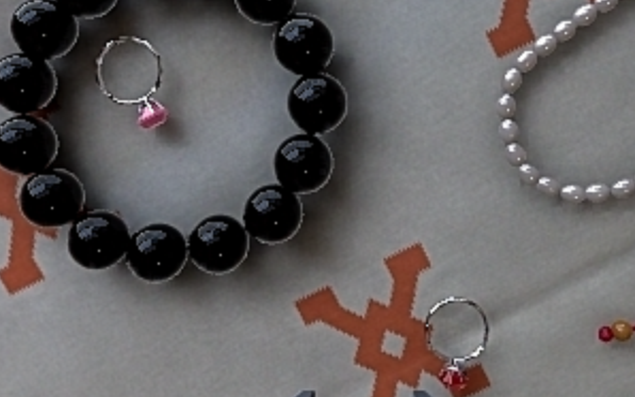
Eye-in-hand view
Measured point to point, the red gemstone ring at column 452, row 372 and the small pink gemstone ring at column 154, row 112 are 11 centimetres apart.
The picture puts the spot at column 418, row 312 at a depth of 19 centimetres.
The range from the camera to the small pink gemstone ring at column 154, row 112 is 17 centimetres.
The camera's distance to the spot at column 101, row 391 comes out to 20 centimetres.
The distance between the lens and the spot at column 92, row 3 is 16 centimetres.
